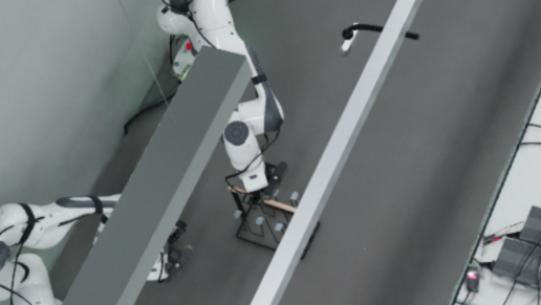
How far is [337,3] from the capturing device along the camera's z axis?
4.989 metres

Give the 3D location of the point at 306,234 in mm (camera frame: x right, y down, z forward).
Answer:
(75, 170, 3179)

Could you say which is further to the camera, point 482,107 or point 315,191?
point 482,107

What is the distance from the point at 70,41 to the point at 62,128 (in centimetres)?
26.7

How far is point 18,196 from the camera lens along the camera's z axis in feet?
14.481

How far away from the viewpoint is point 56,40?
4392 mm

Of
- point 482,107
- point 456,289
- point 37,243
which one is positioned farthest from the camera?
point 482,107

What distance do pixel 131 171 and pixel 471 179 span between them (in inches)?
41.90

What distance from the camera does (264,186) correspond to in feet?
13.860

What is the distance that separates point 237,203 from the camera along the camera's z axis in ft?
14.842

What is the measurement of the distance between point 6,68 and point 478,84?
57.24 inches

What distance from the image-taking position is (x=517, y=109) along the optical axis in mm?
4623

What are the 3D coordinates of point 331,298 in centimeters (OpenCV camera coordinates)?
(17.7, 42.0, 440.5)

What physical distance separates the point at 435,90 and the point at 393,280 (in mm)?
666

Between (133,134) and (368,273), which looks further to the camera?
(133,134)

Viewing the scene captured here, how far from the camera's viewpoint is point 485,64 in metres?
4.738

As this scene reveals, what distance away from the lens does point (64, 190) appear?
182.87 inches
